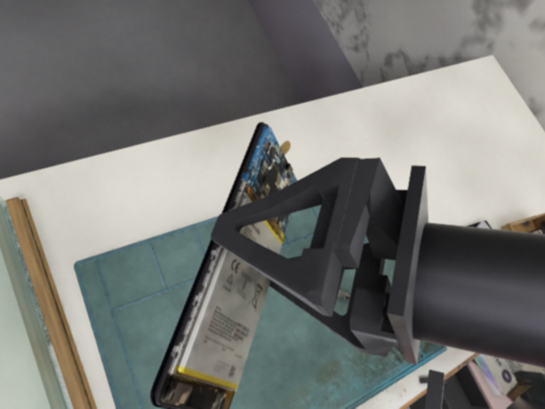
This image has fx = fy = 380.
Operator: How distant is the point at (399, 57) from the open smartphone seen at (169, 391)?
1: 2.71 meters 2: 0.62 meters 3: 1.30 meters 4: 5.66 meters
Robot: 3
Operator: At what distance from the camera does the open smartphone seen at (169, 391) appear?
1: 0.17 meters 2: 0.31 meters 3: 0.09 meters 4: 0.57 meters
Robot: 1
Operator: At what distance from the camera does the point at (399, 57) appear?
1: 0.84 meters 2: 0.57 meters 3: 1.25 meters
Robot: 3
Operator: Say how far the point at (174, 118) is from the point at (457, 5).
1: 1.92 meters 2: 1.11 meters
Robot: 2
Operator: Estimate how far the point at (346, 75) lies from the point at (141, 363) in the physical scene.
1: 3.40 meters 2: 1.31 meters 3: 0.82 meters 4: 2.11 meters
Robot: 2
